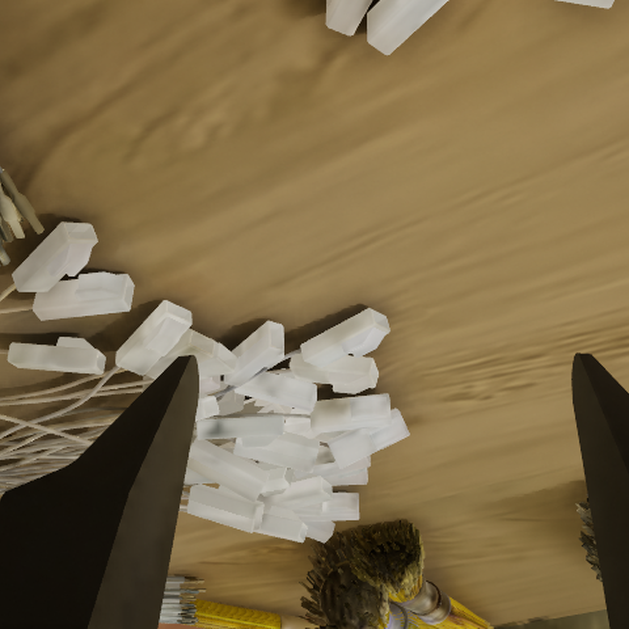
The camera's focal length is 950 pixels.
For alignment with the capped wire at pixel <75, 357>, the direction of travel is left.
With respect to the fingers, the capped white wire at pixel <34, 275> is located on the left.
The gap from the gripper tips to the surface at <353, 482> is around 21.6 centimeters.
